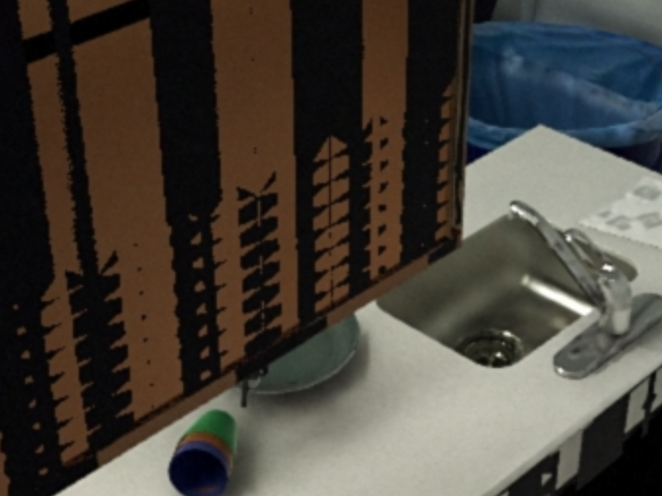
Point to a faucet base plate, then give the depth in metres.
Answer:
(592, 345), 2.074 metres

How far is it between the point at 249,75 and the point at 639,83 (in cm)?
206.0

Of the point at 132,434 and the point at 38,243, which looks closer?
the point at 38,243

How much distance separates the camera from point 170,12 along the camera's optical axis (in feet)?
3.354

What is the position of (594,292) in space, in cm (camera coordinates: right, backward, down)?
(38.6, -210.3, 6.5)

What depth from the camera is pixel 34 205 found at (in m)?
1.002

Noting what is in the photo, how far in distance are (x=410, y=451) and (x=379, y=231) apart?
670mm

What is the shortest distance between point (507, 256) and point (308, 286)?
1.247 meters

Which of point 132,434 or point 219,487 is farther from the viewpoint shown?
point 219,487

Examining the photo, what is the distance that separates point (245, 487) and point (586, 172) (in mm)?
970

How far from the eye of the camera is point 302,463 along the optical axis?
6.223 ft

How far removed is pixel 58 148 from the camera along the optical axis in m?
1.008

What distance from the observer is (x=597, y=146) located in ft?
8.916

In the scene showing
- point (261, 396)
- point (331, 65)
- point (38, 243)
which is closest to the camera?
point (38, 243)

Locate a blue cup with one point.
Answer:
(190, 469)

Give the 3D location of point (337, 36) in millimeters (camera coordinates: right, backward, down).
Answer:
(6, -1164, -171)

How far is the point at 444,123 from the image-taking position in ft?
4.328

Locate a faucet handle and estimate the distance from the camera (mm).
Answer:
(615, 298), 2056 mm

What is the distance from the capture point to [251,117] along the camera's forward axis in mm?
1139

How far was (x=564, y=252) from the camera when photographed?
6.943 feet
